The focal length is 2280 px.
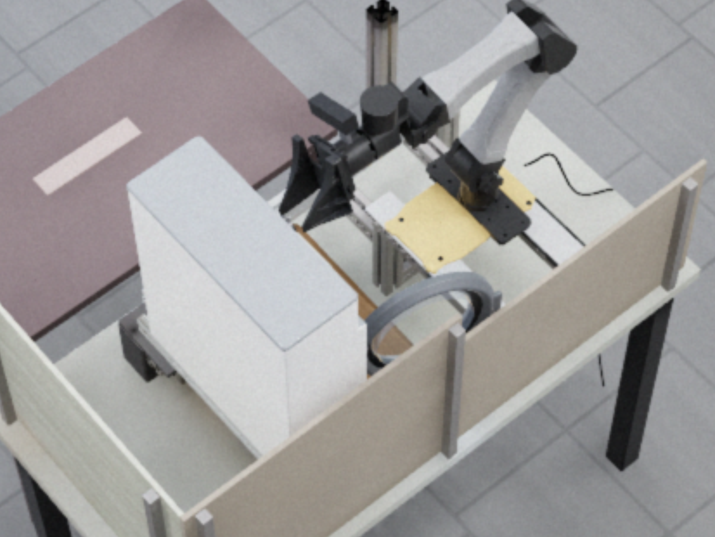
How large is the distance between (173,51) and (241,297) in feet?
3.650

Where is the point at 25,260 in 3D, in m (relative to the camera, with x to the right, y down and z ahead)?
(-0.592, -0.014, 4.049)

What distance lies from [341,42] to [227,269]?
1988mm

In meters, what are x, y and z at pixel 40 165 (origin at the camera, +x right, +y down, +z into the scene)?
(-0.580, -0.189, 4.158)

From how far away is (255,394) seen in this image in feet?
11.456

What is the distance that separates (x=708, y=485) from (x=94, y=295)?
1386 millimetres

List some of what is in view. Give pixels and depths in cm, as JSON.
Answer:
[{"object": "washing machine", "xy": [258, 323], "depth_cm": 327.2}]

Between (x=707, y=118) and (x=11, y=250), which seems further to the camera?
(x=707, y=118)

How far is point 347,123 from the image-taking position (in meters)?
3.349

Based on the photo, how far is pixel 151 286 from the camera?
11.844 feet

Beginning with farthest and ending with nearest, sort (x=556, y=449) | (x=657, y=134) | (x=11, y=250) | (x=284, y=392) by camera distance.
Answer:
1. (x=657, y=134)
2. (x=556, y=449)
3. (x=11, y=250)
4. (x=284, y=392)

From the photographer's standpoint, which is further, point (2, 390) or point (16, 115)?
point (16, 115)

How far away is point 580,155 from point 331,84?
589 mm

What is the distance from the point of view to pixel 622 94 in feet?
16.902

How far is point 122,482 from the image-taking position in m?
3.503

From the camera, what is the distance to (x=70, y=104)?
13.878 ft

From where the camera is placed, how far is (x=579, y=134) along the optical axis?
5094 mm

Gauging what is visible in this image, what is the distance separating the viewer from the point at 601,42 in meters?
5.230
